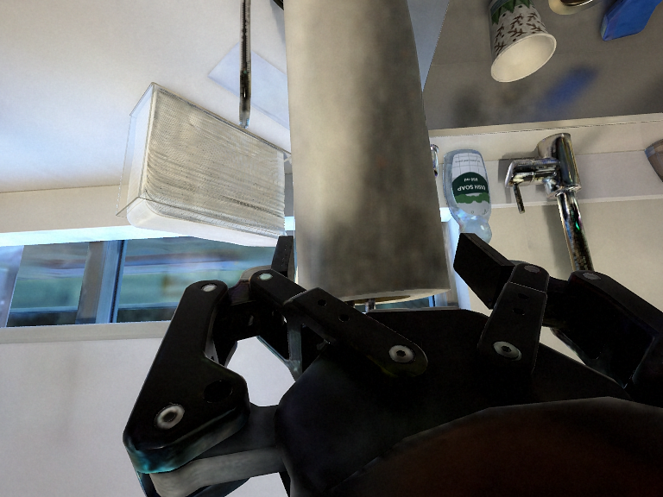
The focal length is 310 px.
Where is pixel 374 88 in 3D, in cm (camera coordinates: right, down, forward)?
(2.3, -8.7, 16.7)

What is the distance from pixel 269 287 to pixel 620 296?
115mm

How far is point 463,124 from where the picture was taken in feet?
1.887

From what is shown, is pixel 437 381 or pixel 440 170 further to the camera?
pixel 440 170

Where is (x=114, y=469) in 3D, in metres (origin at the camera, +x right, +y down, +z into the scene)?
(-0.447, 0.456, 0.631)

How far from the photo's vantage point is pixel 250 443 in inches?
2.54

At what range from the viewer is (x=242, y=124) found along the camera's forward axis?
190 mm

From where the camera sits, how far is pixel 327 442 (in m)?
0.059

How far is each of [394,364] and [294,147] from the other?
151 mm

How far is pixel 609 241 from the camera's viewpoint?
618 millimetres

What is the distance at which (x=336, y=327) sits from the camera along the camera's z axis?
79 mm

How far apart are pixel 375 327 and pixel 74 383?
88.0cm

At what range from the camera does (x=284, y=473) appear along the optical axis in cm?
6.8

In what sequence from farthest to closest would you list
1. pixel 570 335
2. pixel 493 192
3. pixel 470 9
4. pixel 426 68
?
pixel 493 192
pixel 470 9
pixel 426 68
pixel 570 335

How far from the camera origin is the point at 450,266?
701 mm

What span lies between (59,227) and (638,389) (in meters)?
0.928

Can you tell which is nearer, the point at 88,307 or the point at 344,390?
the point at 344,390
